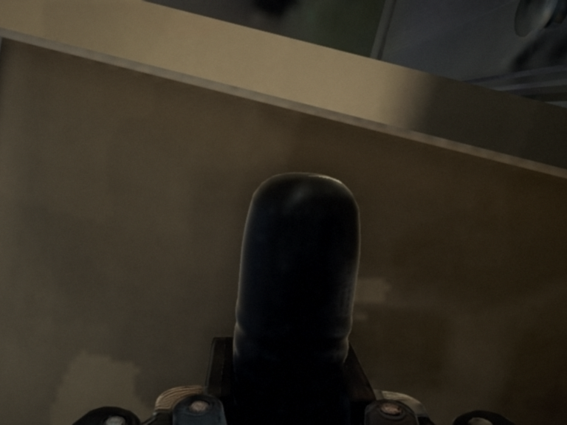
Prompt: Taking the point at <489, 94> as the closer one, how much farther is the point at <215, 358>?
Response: 5.7 centimeters

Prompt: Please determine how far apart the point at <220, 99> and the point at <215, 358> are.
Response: 8.4 centimeters

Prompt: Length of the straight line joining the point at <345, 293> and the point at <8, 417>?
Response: 14.9 centimeters

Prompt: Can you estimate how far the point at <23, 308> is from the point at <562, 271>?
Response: 19.4 centimeters

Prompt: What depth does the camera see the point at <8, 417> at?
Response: 19.9 centimeters

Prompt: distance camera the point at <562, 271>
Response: 19.6 centimeters

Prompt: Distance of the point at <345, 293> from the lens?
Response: 13.4 centimeters

